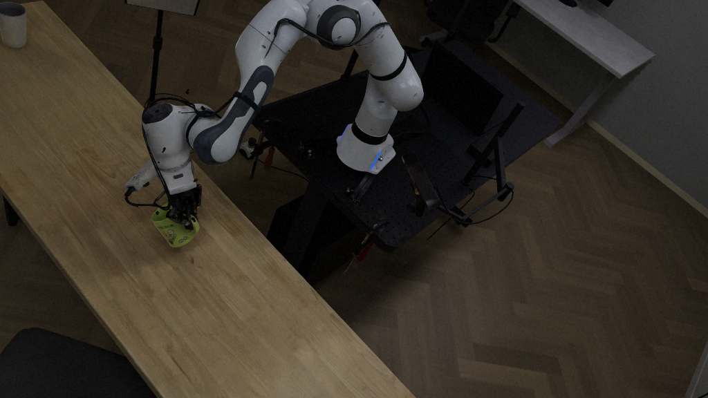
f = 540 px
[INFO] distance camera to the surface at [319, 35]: 125 centimetres.
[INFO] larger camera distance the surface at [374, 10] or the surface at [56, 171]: The surface at [56, 171].
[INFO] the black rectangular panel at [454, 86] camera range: 217 centimetres.
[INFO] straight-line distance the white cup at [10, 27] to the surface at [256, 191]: 124 centimetres.
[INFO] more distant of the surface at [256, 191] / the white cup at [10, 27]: The surface at [256, 191].
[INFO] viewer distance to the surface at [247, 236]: 163 centimetres.
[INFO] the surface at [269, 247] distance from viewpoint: 163 centimetres.
